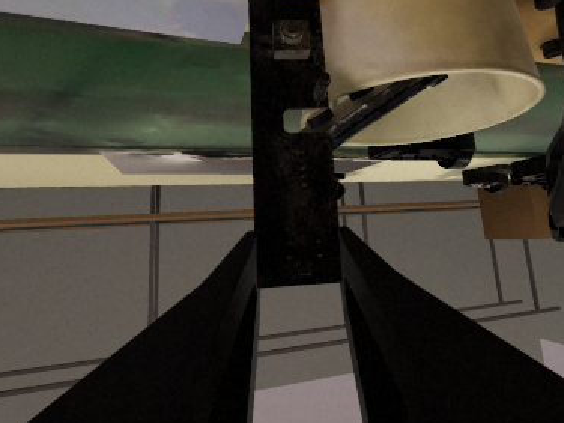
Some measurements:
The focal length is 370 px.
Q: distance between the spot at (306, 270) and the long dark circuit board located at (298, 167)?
3.0 cm or so.
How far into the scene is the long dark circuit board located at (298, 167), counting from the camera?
Depth: 11.3 cm.
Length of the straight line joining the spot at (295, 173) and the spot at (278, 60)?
approx 3.9 cm
